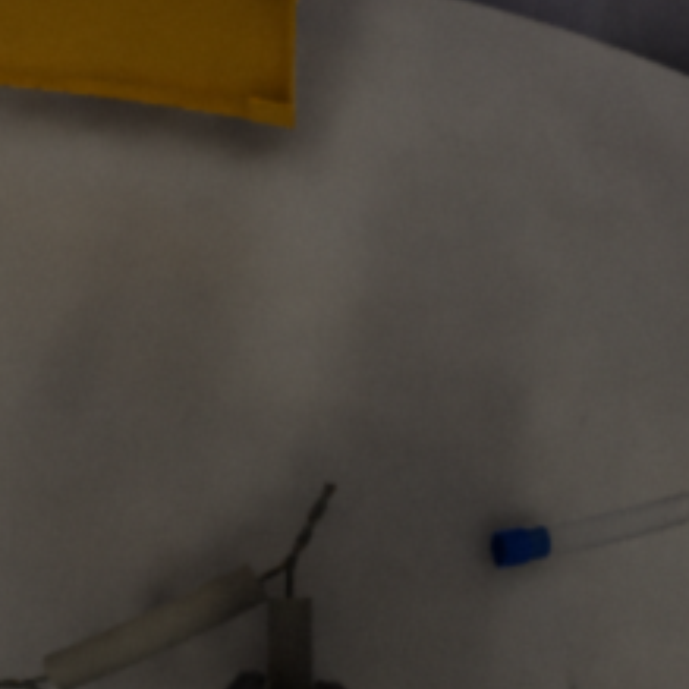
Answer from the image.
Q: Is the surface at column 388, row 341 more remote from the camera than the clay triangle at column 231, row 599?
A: Yes
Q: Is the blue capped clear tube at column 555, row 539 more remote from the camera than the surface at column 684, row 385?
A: No
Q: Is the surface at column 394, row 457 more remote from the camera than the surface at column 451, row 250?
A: No
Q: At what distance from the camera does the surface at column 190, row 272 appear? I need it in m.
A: 0.206
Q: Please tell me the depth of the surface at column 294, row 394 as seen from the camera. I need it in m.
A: 0.194
